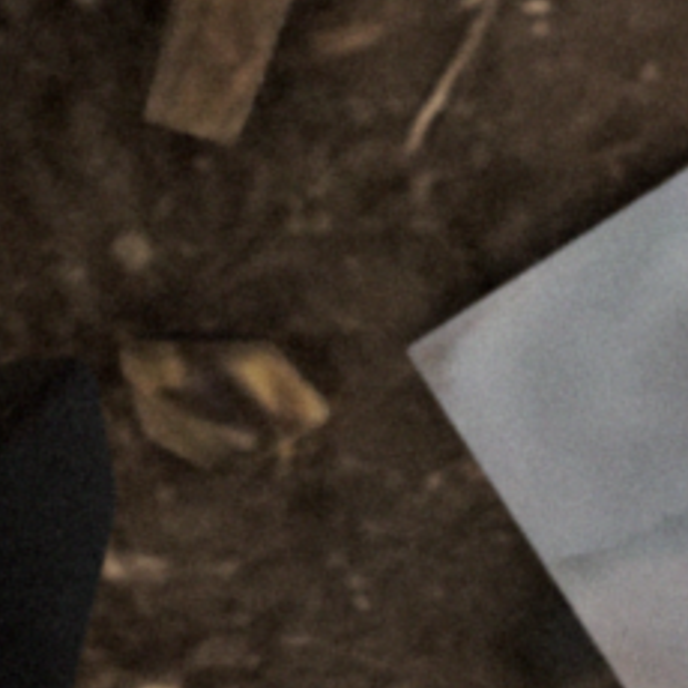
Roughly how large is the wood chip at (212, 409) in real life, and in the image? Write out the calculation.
Real span ≈ 2.6 cm
Opposite edges: (125, 409), (328, 409)
Apparent span = 328 - 125 = 203 px
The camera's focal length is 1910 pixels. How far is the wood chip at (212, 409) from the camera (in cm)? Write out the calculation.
Depth = focal length * real span / apparent span = 1910 * 2.6 / 203 = 24.5 cm
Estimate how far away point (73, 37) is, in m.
0.228
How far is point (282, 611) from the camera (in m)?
0.258
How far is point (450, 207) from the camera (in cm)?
23.5
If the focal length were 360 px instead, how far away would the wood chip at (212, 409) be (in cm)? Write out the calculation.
Depth = focal length * real span / apparent span = 360 * 2.6 / 203 = 4.6 cm
